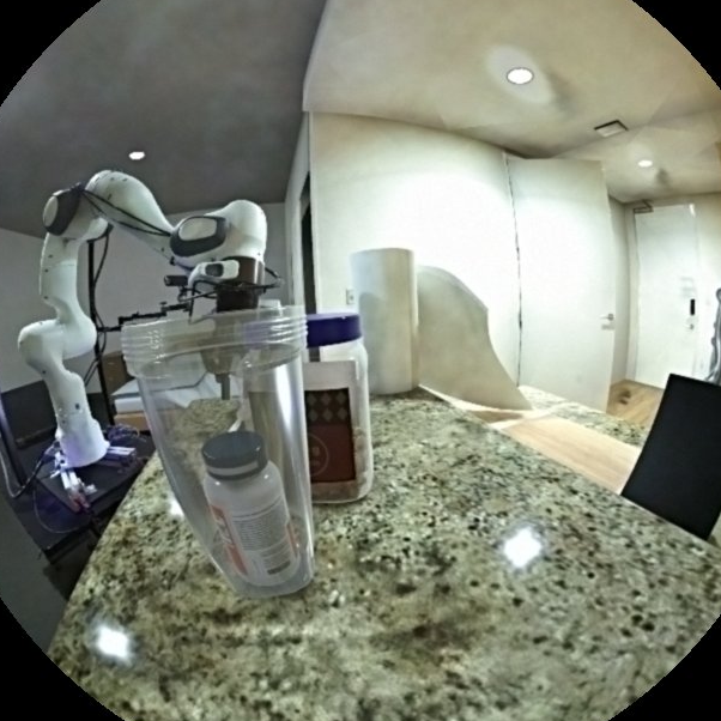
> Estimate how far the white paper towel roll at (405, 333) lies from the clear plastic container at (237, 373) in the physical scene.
0.480 m.
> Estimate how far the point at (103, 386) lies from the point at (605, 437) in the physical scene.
1.604 m.
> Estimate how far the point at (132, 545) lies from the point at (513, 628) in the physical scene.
0.303 m.
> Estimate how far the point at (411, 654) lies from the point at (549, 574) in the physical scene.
0.111 m.
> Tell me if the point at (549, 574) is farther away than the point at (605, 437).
No.
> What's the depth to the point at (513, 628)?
0.116 m.
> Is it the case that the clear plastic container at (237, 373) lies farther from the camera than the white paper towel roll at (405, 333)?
No.
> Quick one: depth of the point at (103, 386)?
0.929 m.
